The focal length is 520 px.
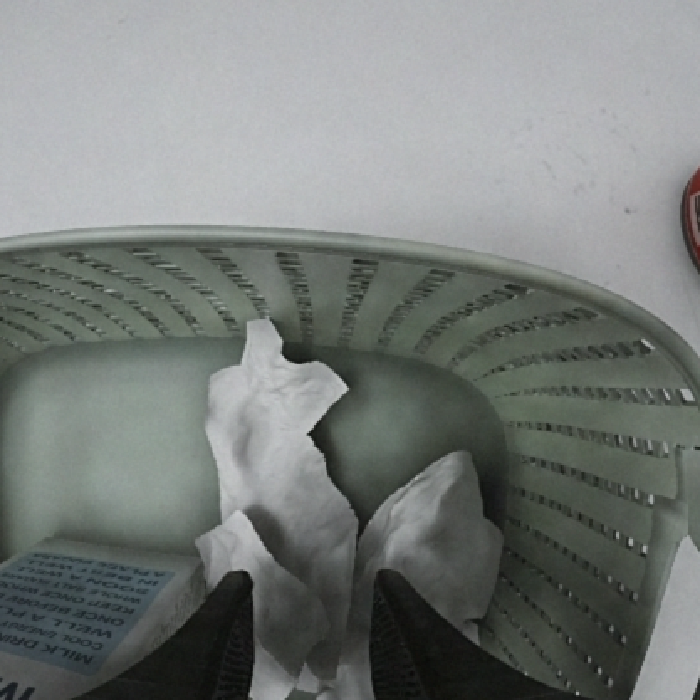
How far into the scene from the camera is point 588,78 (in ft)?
0.540

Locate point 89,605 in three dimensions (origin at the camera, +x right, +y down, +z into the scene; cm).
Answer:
(-6.7, 6.4, 11.0)

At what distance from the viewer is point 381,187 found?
6.43 inches

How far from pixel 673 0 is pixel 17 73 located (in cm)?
27.9

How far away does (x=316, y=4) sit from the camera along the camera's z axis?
0.165 meters

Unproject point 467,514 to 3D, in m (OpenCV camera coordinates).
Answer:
(0.033, 0.044, 0.135)

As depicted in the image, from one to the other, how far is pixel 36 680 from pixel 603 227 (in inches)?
8.09

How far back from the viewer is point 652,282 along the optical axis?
16.3 cm

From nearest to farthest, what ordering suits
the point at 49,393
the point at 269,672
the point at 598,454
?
the point at 598,454, the point at 269,672, the point at 49,393

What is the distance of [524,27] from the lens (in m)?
0.165

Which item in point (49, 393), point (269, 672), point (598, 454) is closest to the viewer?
point (598, 454)

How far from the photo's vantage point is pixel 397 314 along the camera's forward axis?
0.121m

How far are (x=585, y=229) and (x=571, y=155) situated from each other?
27 mm

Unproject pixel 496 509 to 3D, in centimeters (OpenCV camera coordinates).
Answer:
(4.7, 5.0, 15.7)

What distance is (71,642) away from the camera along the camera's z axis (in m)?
0.091

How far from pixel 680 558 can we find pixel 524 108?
0.174 metres

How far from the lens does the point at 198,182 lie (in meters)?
0.163

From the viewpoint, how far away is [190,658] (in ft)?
0.220

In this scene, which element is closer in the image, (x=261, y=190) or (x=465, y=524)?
(x=465, y=524)

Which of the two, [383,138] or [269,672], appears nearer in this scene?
[269,672]

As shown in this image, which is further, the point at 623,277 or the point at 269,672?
the point at 623,277

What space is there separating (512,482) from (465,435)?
2.1cm

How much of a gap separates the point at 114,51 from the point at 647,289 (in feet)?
0.696
